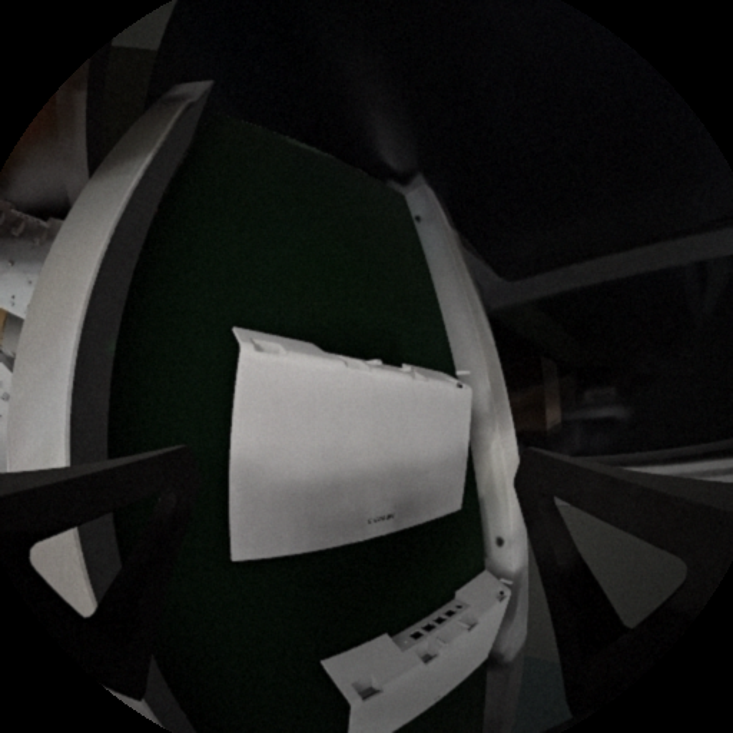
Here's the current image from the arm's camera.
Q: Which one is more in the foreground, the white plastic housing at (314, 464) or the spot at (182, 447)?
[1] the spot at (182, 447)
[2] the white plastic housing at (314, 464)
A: [1] the spot at (182, 447)
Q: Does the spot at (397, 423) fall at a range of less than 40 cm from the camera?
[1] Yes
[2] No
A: [1] Yes
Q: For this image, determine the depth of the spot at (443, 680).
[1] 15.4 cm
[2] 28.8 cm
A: [1] 15.4 cm
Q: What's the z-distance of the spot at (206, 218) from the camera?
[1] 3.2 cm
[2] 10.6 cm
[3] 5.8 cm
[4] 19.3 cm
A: [4] 19.3 cm
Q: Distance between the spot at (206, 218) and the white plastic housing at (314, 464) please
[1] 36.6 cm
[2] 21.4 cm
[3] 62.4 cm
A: [2] 21.4 cm
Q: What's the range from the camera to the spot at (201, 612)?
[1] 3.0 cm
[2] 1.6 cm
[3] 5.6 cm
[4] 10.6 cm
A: [4] 10.6 cm
